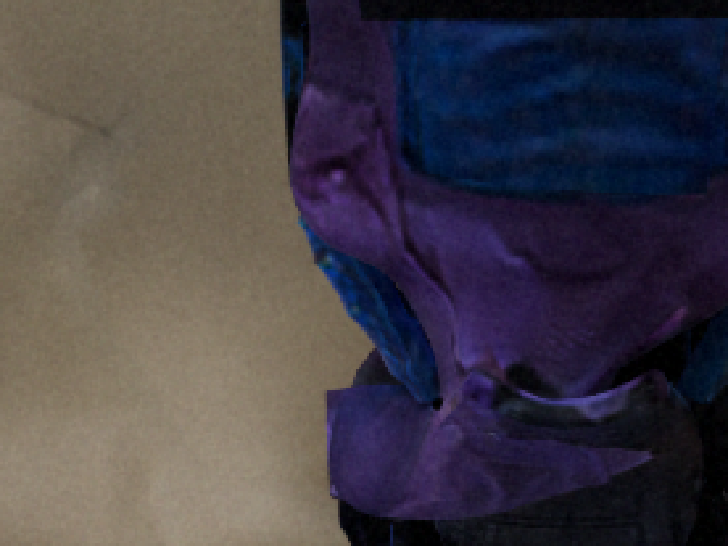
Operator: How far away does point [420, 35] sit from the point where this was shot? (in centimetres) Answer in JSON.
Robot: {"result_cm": 17.0}
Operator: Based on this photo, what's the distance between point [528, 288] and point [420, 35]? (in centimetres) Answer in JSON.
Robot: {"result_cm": 2.9}
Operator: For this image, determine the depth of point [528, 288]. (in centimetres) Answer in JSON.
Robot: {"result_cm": 16.4}
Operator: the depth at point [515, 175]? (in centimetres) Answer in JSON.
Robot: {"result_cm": 16.3}
